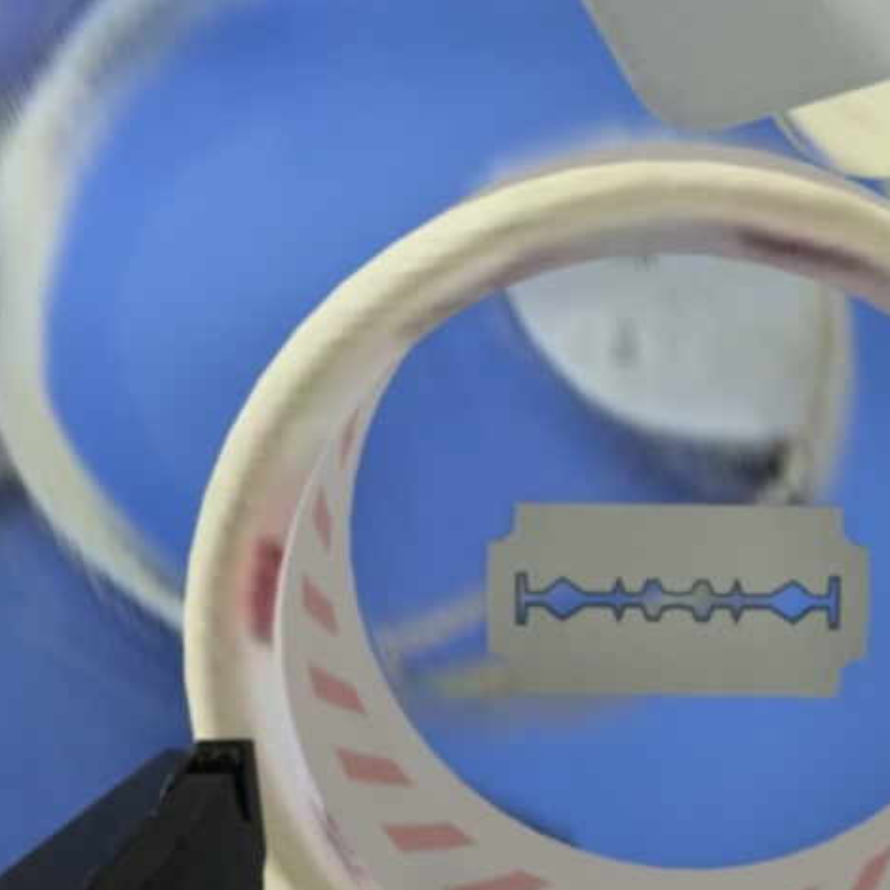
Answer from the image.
The up/down offset of the spot at (366, 870) from the tool axis, in the end effector's frame, is 45 mm down.
The off-center distance of the silver razor blade from the gripper centerline is 7 mm to the left.
The TCP must translate sideways to align with the spot at (366, 870), by 28 mm to the left.
